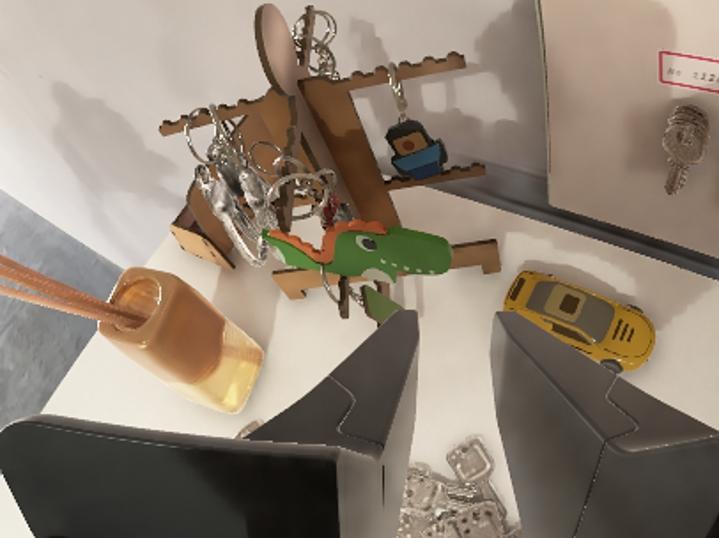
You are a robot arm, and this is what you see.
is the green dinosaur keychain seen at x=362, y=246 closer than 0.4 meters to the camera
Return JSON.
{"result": true}
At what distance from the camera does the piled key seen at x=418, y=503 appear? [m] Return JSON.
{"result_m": 0.262}
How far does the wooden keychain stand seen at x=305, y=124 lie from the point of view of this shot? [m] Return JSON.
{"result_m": 0.212}
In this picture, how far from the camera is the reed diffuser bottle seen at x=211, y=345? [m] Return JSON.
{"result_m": 0.287}
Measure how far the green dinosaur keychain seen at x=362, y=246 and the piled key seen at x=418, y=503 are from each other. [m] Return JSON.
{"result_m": 0.139}
